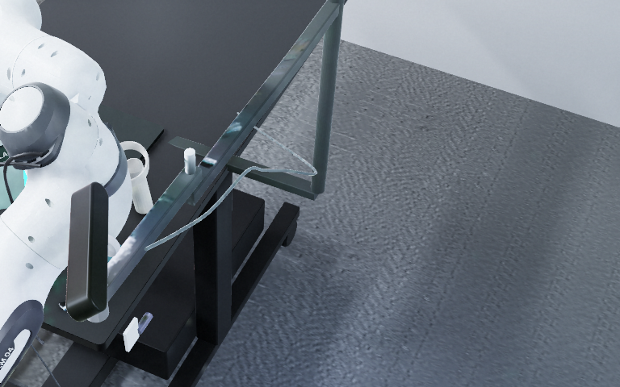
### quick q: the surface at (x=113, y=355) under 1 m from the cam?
No

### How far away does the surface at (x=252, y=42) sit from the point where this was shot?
Approximately 2.24 m

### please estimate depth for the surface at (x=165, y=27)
Approximately 2.25 m

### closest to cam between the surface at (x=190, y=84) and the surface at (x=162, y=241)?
The surface at (x=162, y=241)

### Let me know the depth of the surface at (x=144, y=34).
Approximately 2.23 m

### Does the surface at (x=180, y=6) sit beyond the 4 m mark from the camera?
No

